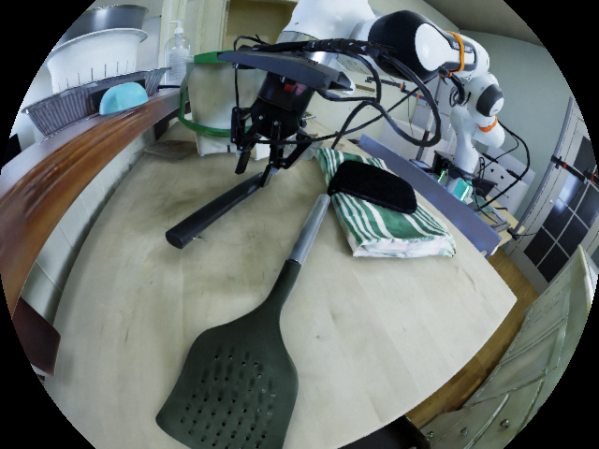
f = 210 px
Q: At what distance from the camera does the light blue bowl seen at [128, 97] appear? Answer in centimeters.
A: 16.0 centimeters
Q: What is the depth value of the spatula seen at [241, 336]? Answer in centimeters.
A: 12.9 centimeters
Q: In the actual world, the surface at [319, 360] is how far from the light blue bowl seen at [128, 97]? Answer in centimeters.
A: 35.1 centimeters
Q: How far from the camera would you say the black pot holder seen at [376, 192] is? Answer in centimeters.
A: 33.5 centimeters
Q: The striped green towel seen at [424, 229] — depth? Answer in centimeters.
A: 28.0 centimeters
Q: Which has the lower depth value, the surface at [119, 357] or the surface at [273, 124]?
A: The surface at [119, 357]
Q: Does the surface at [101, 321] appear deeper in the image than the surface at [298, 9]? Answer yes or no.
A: No
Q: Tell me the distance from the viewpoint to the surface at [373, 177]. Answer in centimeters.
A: 36.8 centimeters
